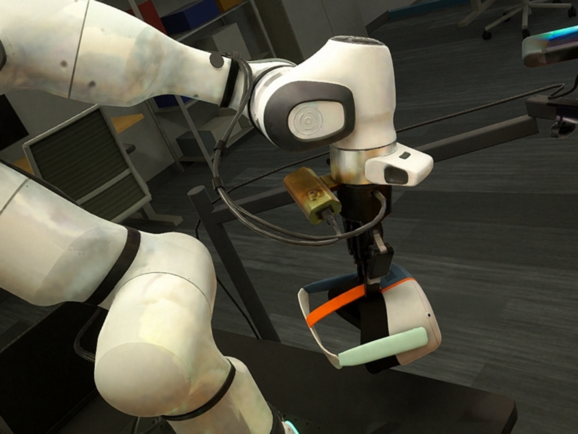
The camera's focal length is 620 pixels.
(1) depth from camera for point x=358, y=40
Tell me briefly.
Solution: Approximately 734 mm.
(2) Let me know the depth of the headset at x=405, y=321. Tell me briefly.
Solution: Roughly 842 mm from the viewpoint.
(3) Is point x=346, y=177 more distant from the camera than 400 mm? Answer yes or no.
Solution: Yes
(4) Could you estimate how far point x=38, y=79 is from the camera? Answer in a sentence.
Solution: It's 643 mm away.
(5) in the picture how much farther away point x=366, y=295 is than point x=122, y=101
Tell me briefly.
Solution: Around 201 mm deeper.
(6) Point x=407, y=165 is how far from the camera? Tell me briefly.
Solution: Roughly 768 mm from the viewpoint.
